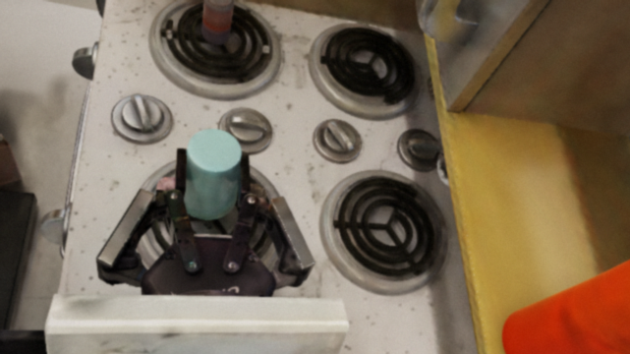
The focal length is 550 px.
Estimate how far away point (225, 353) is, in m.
0.258
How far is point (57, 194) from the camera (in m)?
1.009
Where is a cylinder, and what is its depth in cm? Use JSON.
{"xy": [214, 26], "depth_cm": 53.1}
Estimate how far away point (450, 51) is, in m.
0.312
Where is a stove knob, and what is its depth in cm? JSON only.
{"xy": [148, 120], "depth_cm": 49.7}
